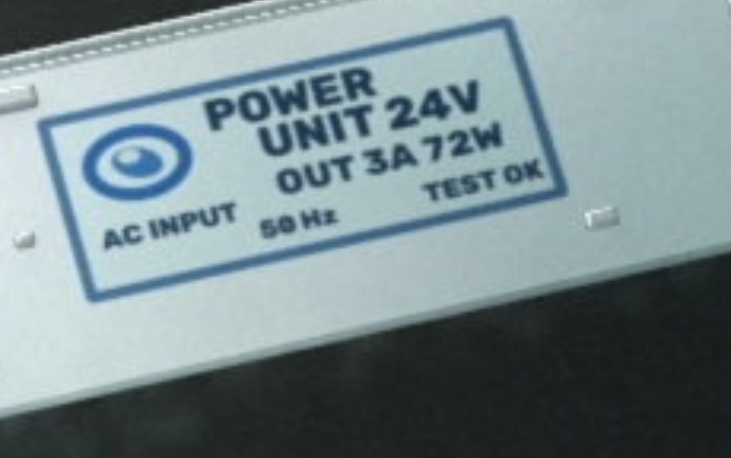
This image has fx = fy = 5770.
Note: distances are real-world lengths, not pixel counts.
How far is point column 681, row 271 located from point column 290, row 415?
4.2 cm
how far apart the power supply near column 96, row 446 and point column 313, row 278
2.8 cm
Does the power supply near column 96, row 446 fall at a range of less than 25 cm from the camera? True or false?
False
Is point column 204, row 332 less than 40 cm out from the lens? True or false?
False
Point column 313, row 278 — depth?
57.2 cm
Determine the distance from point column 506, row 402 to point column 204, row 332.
4.0 cm
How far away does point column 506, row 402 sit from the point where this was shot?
59.4 cm
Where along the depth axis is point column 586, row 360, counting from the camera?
59.0 cm
